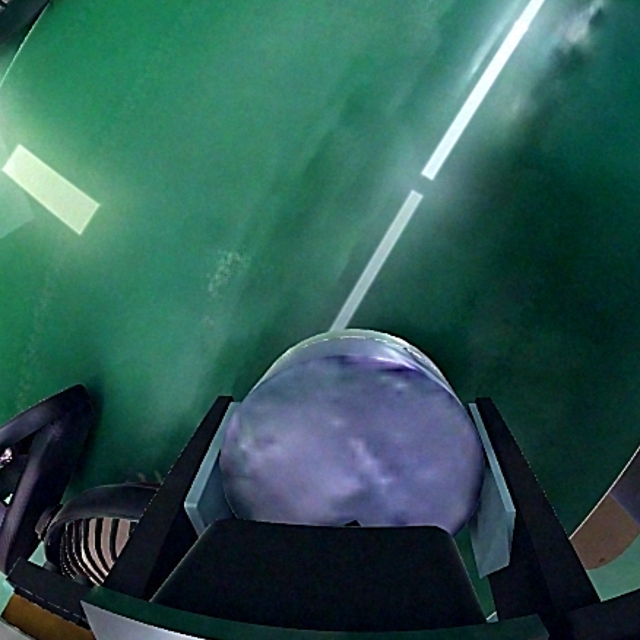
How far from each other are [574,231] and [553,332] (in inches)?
1.67

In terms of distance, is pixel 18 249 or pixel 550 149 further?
pixel 18 249

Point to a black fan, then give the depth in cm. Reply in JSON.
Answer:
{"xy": [31, 10], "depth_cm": 13.6}

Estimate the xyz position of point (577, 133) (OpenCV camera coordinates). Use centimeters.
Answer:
(10.5, -7.7, 12.3)

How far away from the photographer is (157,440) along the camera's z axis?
0.553 ft

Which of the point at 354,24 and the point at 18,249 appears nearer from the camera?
the point at 354,24

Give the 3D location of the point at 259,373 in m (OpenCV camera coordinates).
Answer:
(-0.025, 0.021, 0.156)

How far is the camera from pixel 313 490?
8.4 centimetres

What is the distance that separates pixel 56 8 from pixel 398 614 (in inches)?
11.23

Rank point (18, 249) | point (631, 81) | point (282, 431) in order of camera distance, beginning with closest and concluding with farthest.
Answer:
point (282, 431) < point (631, 81) < point (18, 249)

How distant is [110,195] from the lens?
15.3 centimetres

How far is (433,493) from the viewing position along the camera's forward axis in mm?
81

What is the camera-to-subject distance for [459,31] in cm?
12.3

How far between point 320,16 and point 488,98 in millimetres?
78

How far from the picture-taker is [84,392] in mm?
156

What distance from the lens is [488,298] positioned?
14.0 cm

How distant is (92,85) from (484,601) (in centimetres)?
33.5

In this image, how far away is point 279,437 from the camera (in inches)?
3.24
